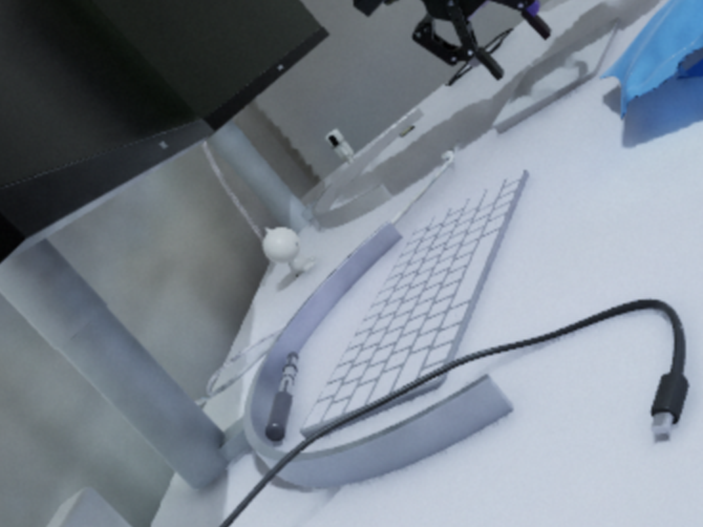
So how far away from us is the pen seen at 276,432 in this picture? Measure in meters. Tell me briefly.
Around 0.540m.
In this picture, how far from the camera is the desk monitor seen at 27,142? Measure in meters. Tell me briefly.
Approximately 0.307m.
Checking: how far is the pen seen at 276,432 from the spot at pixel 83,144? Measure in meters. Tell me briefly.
0.249m
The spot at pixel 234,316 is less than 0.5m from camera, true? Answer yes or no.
no
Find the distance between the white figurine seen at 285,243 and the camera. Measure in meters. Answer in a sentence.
It's about 0.926m away.
